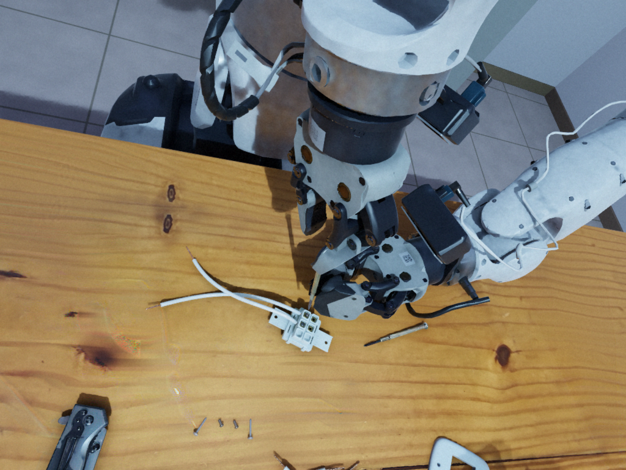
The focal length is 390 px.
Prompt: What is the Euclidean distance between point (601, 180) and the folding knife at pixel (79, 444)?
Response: 22.7 in.

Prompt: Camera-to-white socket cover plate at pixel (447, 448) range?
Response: 18.1 in.

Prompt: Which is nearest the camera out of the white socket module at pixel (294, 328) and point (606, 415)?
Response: The white socket module at pixel (294, 328).

